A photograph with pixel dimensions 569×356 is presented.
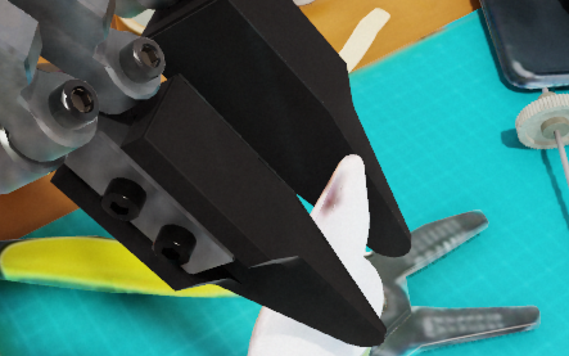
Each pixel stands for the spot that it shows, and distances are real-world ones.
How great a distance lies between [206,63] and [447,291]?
0.585 ft

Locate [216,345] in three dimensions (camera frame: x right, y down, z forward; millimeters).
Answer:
(-21, 51, 296)

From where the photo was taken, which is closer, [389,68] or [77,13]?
[77,13]

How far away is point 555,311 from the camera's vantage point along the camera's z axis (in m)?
0.30

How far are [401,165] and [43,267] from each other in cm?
12.9

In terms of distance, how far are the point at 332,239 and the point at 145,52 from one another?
4.7 centimetres

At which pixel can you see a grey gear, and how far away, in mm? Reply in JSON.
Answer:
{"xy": [533, 122], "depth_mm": 338}

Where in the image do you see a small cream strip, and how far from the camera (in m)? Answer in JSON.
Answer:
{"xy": [370, 25], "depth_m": 0.398}

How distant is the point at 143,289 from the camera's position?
0.31 m

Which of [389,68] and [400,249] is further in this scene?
[389,68]

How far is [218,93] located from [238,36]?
13mm

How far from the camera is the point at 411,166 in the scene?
345 millimetres

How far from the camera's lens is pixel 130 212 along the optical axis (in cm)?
12.8

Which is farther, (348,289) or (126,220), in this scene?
(348,289)

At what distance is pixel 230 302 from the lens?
0.31m

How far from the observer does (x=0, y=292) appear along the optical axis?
0.31 metres

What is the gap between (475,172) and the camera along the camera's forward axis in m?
0.34

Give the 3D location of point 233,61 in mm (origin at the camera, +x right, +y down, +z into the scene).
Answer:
(-8, -18, 150)

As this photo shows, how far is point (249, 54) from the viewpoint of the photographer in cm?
14.8
